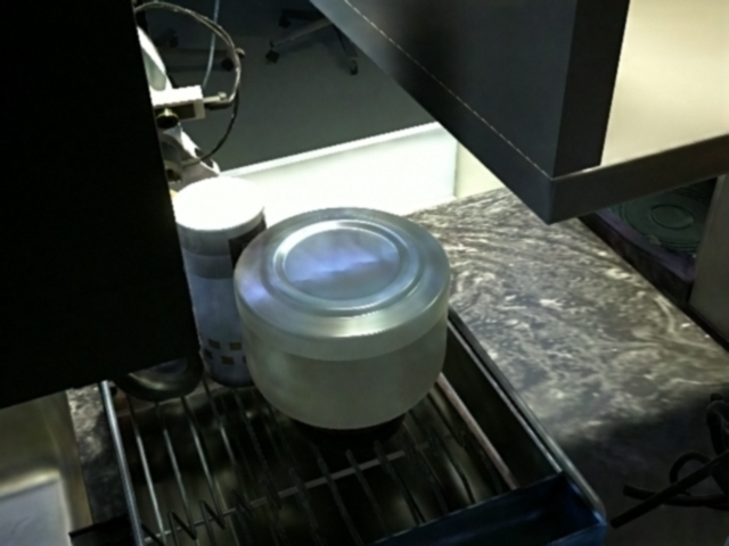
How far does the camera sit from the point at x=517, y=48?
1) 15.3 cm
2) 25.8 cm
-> 2) 25.8 cm
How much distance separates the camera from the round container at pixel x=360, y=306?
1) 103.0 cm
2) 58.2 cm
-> 2) 58.2 cm
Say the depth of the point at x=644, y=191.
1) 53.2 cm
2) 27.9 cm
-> 2) 27.9 cm
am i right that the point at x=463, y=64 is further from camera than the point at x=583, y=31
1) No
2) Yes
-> 2) Yes
